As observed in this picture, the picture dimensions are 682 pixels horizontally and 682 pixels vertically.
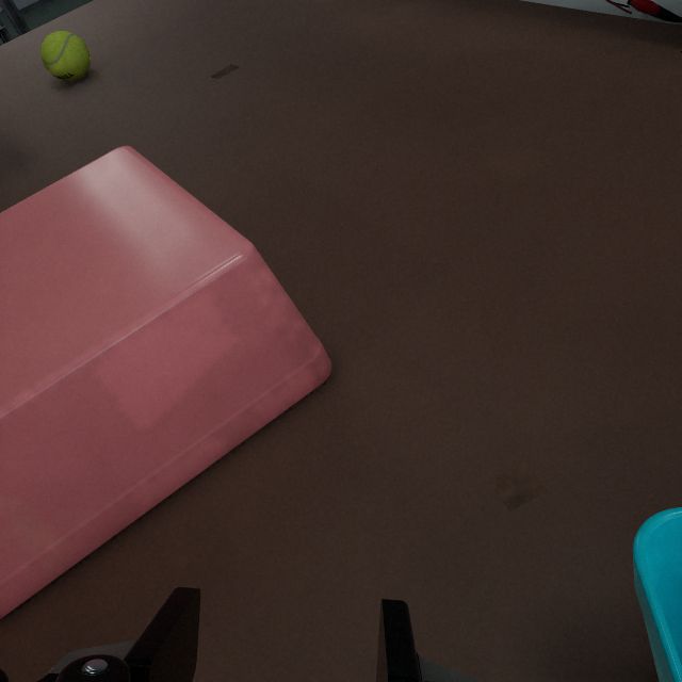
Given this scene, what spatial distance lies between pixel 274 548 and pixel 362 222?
278mm

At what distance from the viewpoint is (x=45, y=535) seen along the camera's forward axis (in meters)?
0.34

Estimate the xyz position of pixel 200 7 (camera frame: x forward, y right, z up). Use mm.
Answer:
(1060, -231, 550)

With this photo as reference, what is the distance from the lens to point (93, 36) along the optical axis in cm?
111.7

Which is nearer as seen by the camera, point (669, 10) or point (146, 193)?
point (146, 193)

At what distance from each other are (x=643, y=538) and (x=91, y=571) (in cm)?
29.3

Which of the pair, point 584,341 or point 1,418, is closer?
point 1,418

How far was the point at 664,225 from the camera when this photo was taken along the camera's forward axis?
424 mm

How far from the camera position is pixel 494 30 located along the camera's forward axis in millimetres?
698

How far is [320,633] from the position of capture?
30.0cm

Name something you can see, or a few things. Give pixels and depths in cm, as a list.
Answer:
- tennis ball [63,50]: 92.4 cm

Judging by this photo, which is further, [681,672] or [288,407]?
[288,407]

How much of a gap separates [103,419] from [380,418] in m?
0.15

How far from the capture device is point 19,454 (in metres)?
0.32

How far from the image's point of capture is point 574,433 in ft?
1.10

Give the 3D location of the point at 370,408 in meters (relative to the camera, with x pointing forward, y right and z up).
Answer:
(0.384, 0.018, -0.040)

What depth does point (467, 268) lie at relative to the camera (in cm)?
44.7

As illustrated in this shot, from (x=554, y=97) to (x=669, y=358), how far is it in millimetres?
314
